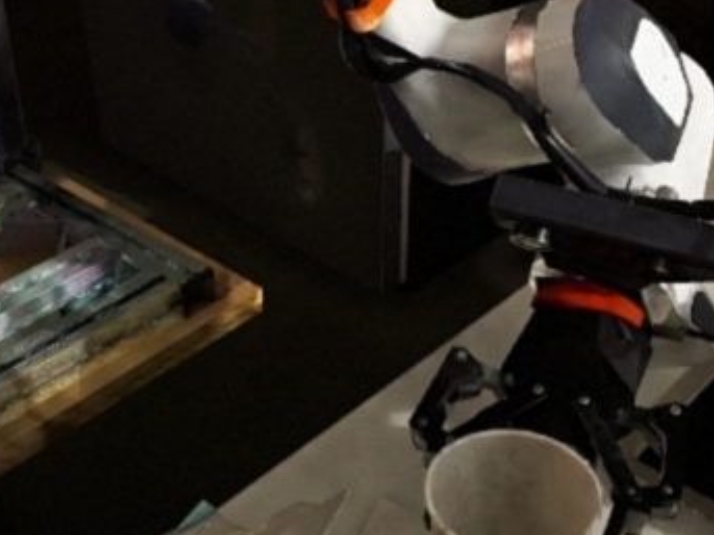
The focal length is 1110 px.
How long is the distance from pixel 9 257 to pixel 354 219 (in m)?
1.129

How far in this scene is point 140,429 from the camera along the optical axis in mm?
2004

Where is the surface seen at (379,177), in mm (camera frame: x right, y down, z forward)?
(45, -166, 2077)

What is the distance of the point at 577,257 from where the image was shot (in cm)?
61.1

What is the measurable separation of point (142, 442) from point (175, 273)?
1.024 m

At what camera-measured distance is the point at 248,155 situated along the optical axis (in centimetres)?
233.6

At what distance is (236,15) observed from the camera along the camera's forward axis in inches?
85.40

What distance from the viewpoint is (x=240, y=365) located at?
84.54 inches

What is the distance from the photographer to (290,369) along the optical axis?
2.137 meters

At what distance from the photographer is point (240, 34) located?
7.168ft

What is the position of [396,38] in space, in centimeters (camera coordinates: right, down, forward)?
(2.4, -13.6, 66.2)

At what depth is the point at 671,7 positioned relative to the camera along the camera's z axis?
2.122m

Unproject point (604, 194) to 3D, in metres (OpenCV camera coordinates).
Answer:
(0.137, -0.040, 0.605)

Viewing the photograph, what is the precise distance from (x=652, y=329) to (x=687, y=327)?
0.108ft

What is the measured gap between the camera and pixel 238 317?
1.059 metres

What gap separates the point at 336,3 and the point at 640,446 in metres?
0.349

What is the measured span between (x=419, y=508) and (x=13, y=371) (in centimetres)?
38.7
